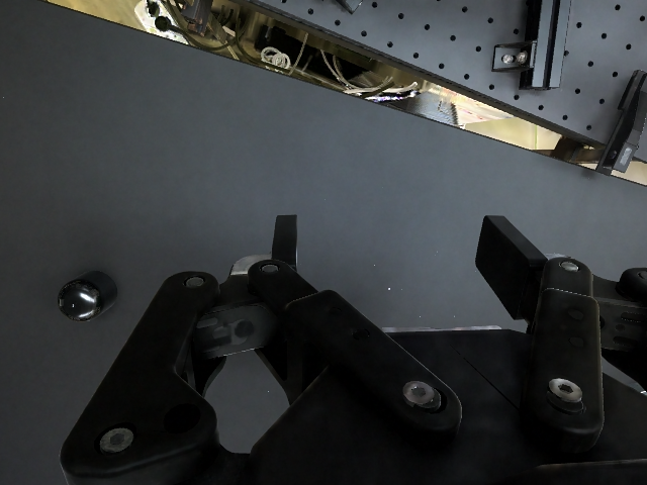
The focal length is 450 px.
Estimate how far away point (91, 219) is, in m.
0.537
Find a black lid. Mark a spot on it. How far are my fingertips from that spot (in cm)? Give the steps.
Where the fingertips would meet: pixel (384, 229), depth ≈ 17.4 cm
Black lid: pixel (95, 288), depth ≈ 51.4 cm
Forward = object depth - fingertip depth = 51.4 - 17.4 = 34.0 cm
Right of the fingertips ≈ -28.4 cm
Down from the fingertips ≈ 5.8 cm
Straight-line distance = sqrt(forward^2 + right^2 + down^2) = sqrt(34.0^2 + (-28.4)^2 + 5.8^2) = 44.7 cm
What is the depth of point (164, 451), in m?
0.070
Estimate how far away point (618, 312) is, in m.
0.119
